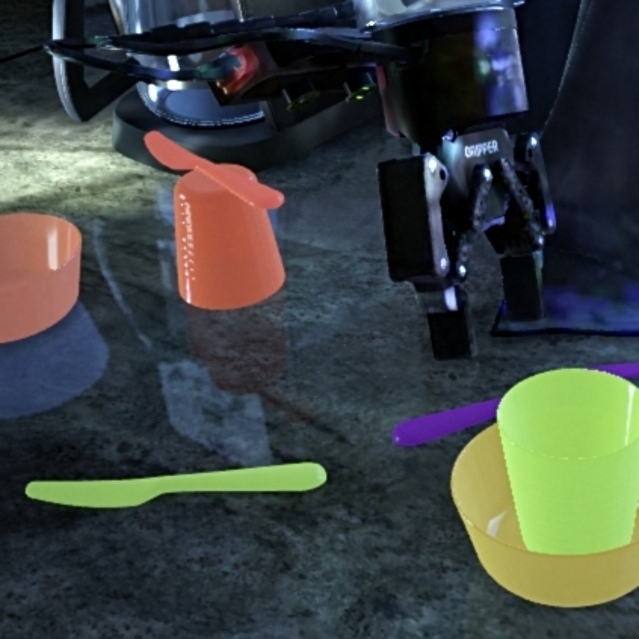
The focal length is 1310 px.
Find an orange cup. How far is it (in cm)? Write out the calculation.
Pixel: (222, 254)
Endpoints: (176, 241), (274, 235)
Apparent span = √((274 − 176)² + (241 − 235)²) = 98 px
Physical span ≈ 6.8 cm
Distance = focal length × physical span / apparent span = 1310 × 6.8 / 98 = 90.9 cm
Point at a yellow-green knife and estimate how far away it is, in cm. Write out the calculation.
Pixel: (295, 481)
Endpoints: (32, 497), (326, 476)
Apparent span = √((326 − 32)² + (497 − 476)²) = 295 px
Physical span ≈ 17.0 cm
Distance = focal length × physical span / apparent span = 1310 × 17.0 / 295 = 75.5 cm
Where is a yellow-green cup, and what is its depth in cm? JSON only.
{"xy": [567, 429], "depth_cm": 69.7}
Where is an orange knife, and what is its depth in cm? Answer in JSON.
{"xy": [250, 195], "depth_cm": 87.3}
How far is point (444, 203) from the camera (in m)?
0.664
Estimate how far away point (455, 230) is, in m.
0.650
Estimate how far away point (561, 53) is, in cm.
107.6
